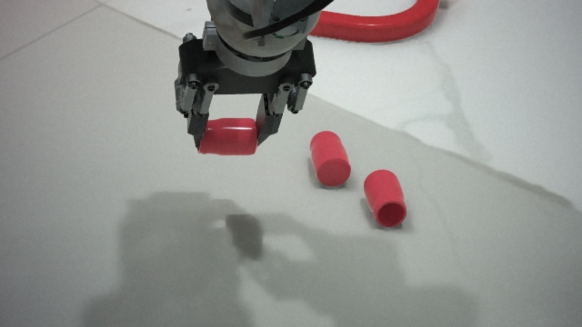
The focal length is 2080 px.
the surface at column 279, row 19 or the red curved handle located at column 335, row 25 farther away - The red curved handle located at column 335, row 25.
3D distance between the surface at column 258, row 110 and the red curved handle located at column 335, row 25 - 0.3 m.
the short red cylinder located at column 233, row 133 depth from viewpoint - 1.5 m.
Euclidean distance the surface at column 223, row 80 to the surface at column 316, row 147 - 0.2 m.
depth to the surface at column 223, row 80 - 1.4 m.
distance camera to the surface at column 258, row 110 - 1.5 m.
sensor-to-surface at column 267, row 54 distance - 1.4 m.
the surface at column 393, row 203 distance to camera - 1.5 m.
